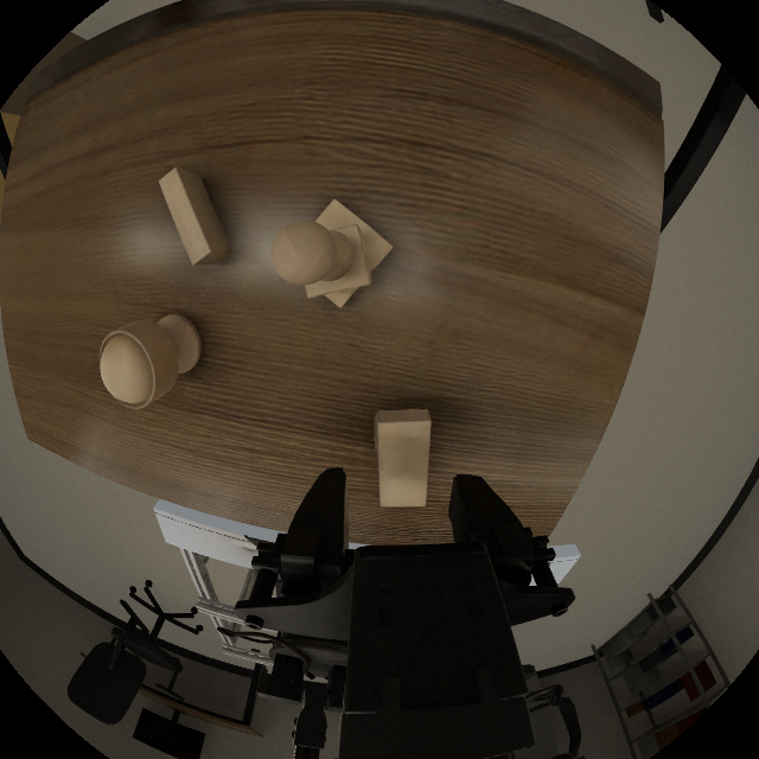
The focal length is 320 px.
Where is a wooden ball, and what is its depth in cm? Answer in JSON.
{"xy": [121, 378], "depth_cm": 12.8}
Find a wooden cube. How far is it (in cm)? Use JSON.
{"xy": [361, 273], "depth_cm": 14.2}
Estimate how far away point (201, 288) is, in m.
0.18
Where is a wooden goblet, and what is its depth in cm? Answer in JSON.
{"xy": [164, 339], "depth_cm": 15.0}
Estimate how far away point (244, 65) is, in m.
0.12
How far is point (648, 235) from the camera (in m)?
0.16
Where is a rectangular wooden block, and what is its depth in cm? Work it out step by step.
Location: (407, 454)
Edge pixels: (378, 458), (429, 458)
Size in pixels = 429 - 378 = 51 px
True size ≈ 2.8 cm
Depth = focal length · true size / size in pixels = 320 · 2.8 / 51 = 17.6 cm
